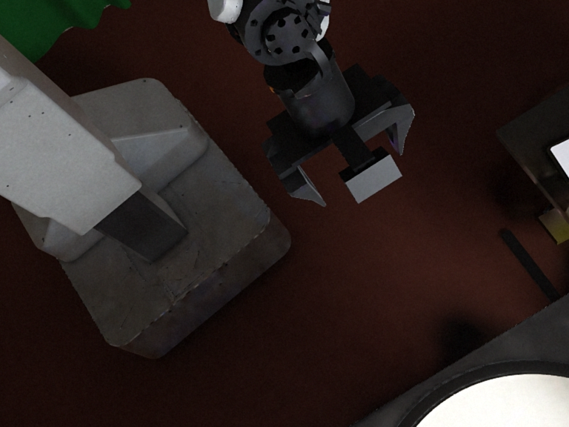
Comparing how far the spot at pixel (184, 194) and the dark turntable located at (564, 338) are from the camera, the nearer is the dark turntable located at (564, 338).
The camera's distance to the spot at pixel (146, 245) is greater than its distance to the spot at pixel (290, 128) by 94.2 cm.
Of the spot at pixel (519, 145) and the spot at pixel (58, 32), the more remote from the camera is the spot at pixel (58, 32).
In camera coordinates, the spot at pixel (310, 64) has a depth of 55.0 cm.
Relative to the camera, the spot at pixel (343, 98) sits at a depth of 57.4 cm.
